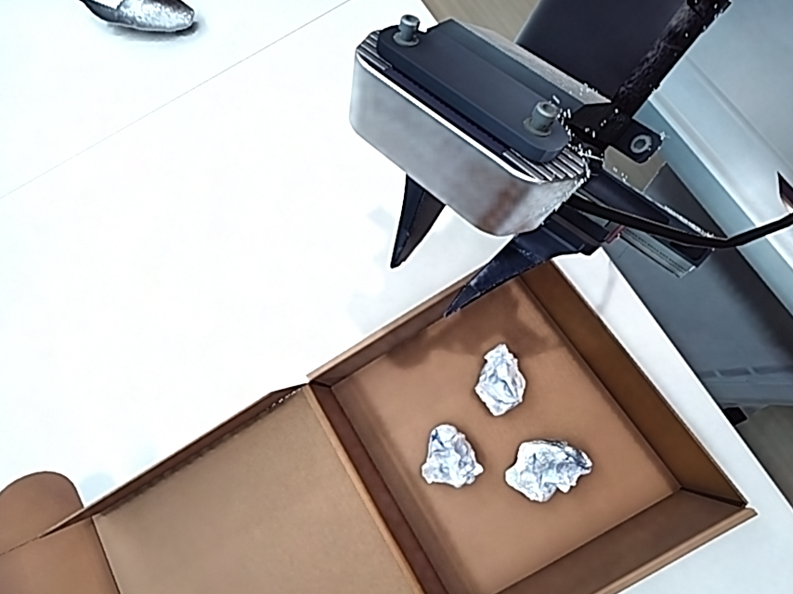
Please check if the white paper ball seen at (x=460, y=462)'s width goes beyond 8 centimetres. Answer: no
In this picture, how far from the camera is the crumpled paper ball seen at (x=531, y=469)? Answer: 28.9 centimetres
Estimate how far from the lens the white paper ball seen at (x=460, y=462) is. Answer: 28.7 centimetres
